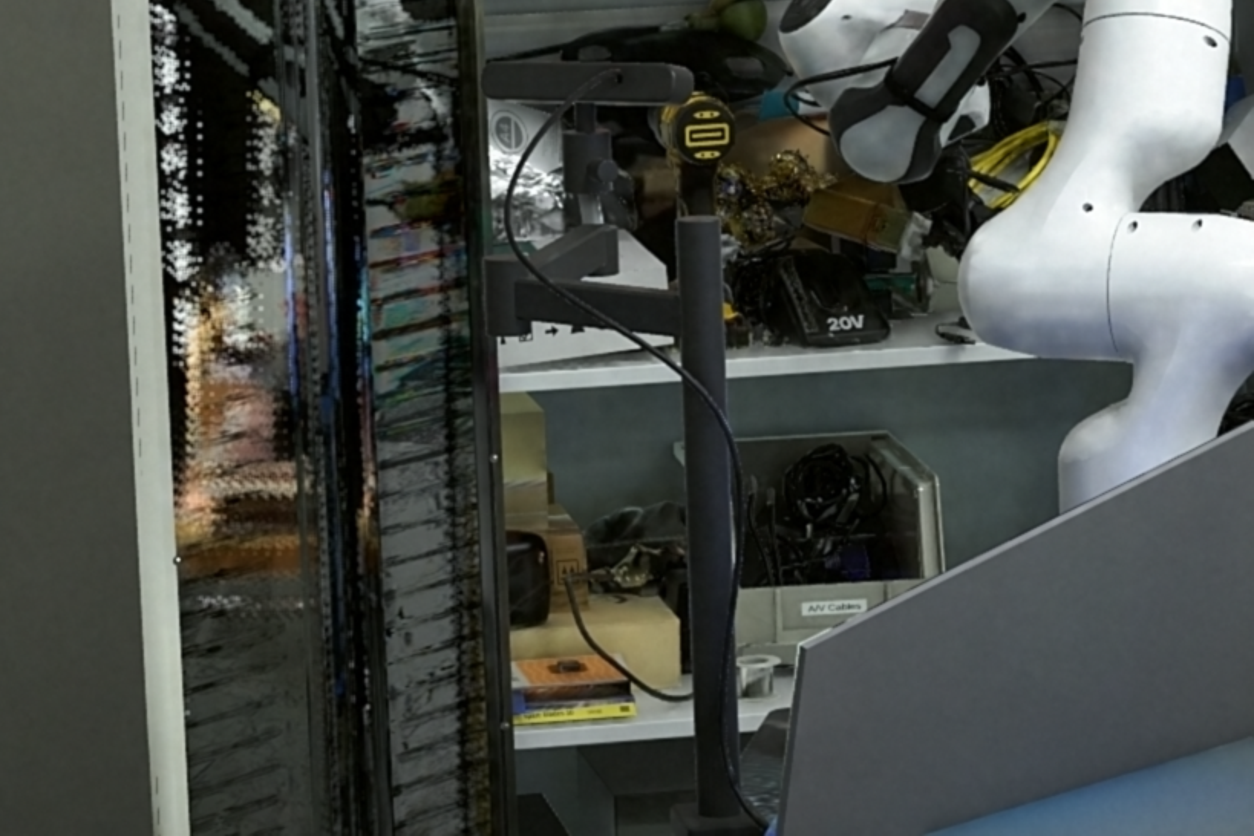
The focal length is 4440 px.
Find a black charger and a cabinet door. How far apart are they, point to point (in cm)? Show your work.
Black charger: pixel (832, 282), depth ≈ 398.6 cm
Cabinet door: pixel (277, 532), depth ≈ 362.8 cm
Difference across the image ≈ 51.7 cm
Depth difference = 398.6 − 362.8 = 35.8 cm
Distance = √(difference across the image² + depth difference²) = √(51.7² + 35.8²) = 62.9 cm
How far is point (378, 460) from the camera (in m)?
3.724
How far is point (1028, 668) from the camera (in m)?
2.858
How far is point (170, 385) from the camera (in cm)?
352.5
